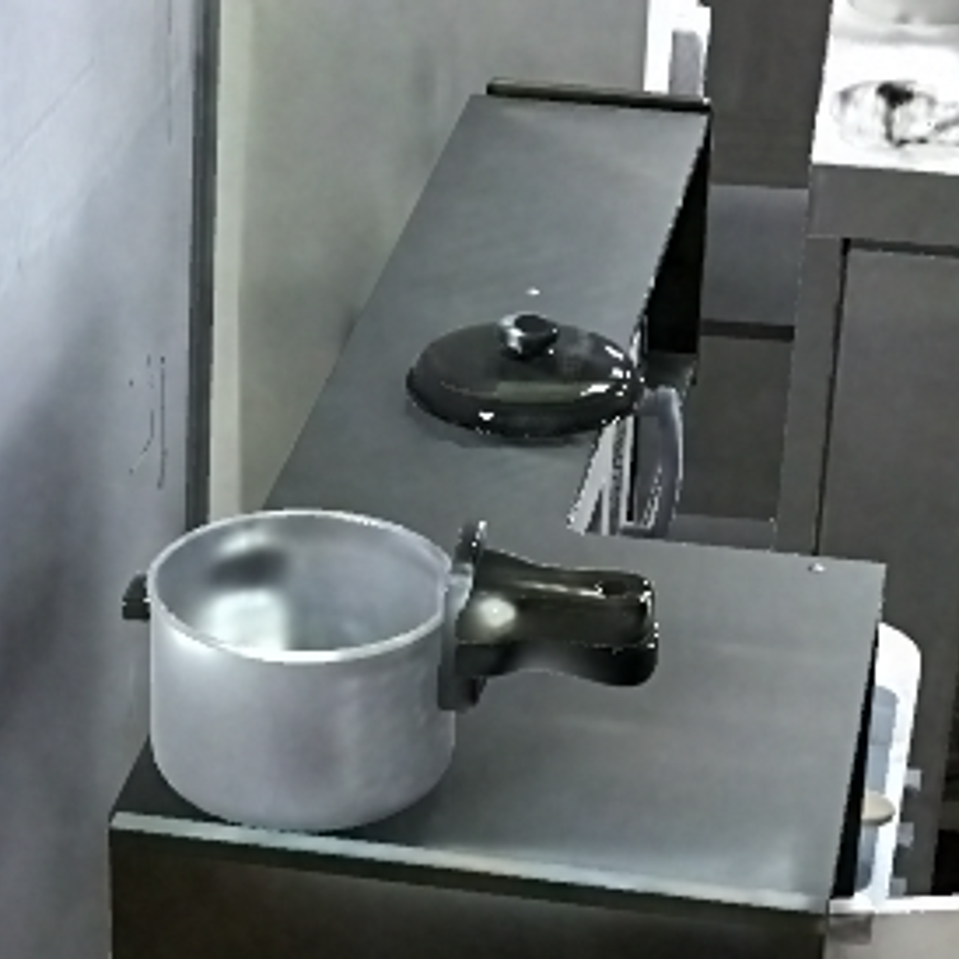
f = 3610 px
How far from the camera would you say the grey pot is? Answer in m.
1.53 m
Estimate the actual length of the black lid. Answer in m.
0.12 m
Along the viewing direction, how far away is the black lid? Answer in m.
1.78 m
